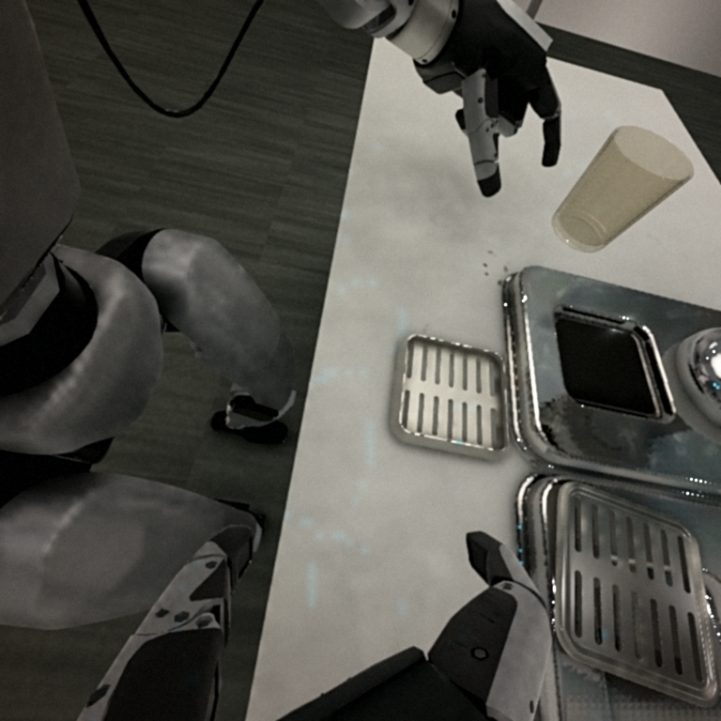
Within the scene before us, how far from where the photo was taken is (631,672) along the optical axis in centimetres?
18.9

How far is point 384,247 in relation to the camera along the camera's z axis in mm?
353

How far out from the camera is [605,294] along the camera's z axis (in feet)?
1.132

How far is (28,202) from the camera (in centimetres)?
12.9

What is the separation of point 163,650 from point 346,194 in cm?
39.5

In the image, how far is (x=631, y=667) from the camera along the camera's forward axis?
7.53 inches

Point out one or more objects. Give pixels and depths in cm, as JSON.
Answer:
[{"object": "drink dispenser", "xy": [604, 366], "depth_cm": 31.2}, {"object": "translucent cup", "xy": [616, 202], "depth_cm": 34.4}]

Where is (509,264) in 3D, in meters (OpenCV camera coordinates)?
(0.167, -0.108, 0.375)

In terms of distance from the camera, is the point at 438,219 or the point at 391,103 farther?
the point at 391,103

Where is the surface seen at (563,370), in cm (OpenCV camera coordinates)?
(18.4, 0.9, 30.3)

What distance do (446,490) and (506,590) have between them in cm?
14.8

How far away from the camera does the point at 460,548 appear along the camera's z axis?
0.771ft

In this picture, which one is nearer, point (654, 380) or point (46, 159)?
point (46, 159)

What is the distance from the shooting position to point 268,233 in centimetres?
126.6

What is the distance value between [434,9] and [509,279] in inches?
9.19

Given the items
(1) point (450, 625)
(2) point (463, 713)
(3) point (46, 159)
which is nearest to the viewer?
(2) point (463, 713)

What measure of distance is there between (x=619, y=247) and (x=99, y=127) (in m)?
1.863

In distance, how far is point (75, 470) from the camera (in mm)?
242
